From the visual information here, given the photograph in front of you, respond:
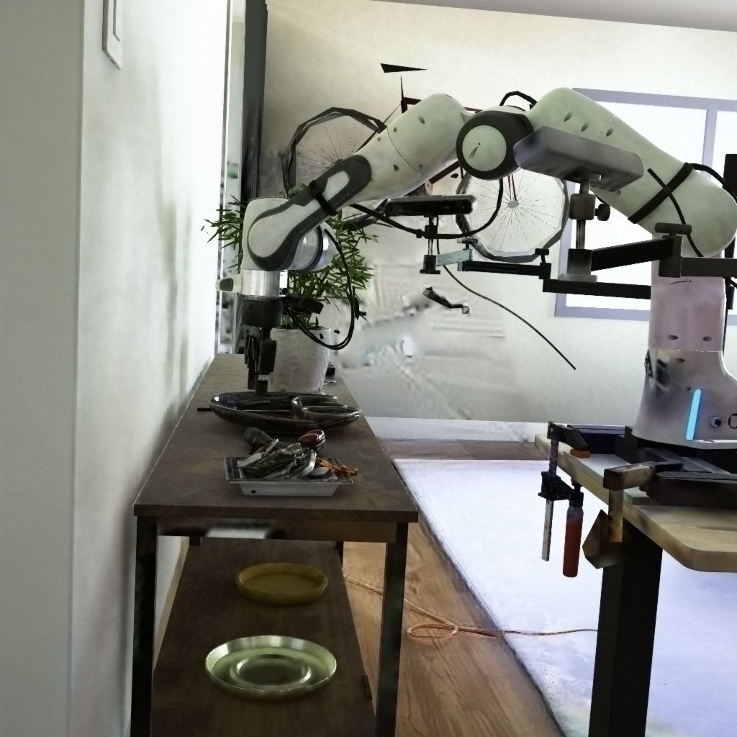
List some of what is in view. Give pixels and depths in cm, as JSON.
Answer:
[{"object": "metal dish", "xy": [249, 674], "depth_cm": 146.2}, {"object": "saucer", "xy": [278, 589], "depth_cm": 182.4}]

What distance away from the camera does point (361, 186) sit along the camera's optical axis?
1.516 m

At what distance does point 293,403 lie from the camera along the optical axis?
5.624 ft

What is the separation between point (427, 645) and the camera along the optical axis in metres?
2.659

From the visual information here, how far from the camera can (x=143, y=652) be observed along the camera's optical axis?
1.214 meters

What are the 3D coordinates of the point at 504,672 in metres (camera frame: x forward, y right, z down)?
(2.512, 0.362, 0.811)

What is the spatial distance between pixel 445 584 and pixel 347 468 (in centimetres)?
184.9

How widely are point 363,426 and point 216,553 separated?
49.6cm

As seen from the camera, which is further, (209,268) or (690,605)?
(690,605)

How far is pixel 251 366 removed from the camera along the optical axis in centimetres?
177.3

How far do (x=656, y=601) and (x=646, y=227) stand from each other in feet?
1.868

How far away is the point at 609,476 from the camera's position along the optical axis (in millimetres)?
1283

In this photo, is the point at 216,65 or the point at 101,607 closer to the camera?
the point at 101,607

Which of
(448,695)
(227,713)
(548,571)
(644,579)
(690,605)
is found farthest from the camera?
(548,571)

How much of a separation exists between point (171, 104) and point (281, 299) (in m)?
0.406

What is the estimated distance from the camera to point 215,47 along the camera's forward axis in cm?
256.3

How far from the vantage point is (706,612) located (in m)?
3.019

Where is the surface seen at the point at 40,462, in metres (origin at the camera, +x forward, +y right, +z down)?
(0.829, -0.289, 0.083)
